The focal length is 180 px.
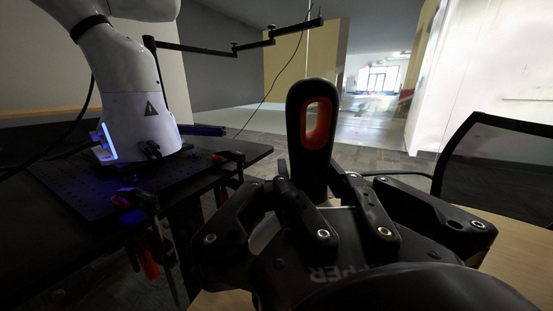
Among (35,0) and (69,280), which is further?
(69,280)

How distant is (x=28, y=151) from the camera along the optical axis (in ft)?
1.904

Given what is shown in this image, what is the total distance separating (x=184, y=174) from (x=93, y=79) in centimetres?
29.7

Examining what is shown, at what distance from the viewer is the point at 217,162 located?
45.3 cm

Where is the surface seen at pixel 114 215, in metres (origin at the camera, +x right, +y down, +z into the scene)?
(-0.250, 0.092, 0.276)

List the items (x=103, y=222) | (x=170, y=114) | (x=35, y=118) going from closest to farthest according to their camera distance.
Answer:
(x=103, y=222)
(x=170, y=114)
(x=35, y=118)

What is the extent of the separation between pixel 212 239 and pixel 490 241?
0.392 feet

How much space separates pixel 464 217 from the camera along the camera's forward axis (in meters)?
0.086

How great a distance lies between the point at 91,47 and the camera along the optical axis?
31.5 centimetres

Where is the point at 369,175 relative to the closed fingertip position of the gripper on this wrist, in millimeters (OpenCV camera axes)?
(456, 91, 758)

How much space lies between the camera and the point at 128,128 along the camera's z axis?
0.367 m

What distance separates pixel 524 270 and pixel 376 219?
50.3cm

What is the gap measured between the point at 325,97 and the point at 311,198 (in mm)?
85

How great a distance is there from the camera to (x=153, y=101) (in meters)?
0.384

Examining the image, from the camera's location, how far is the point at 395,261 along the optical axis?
68mm

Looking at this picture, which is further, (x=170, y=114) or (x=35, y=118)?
(x=35, y=118)

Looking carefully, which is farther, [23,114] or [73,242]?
[23,114]

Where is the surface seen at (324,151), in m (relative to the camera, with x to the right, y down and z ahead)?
(0.035, -0.003, 0.133)

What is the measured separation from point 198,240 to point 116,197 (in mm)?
325

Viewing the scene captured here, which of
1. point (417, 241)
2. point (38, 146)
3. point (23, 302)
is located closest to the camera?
point (417, 241)

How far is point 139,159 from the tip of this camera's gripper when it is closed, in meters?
0.381

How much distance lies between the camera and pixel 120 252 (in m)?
1.016

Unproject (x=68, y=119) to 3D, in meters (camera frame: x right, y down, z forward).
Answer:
(-0.771, -0.132, 0.665)

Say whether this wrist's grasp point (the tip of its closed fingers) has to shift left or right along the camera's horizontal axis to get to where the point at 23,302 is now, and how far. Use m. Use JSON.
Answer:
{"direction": "left", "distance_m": 0.289}

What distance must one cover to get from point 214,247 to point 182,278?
128.8 cm

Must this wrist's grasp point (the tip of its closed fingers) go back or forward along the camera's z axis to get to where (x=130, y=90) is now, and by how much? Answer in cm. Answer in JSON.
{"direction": "forward", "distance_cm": 17.8}

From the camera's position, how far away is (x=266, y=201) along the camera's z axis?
0.121 metres
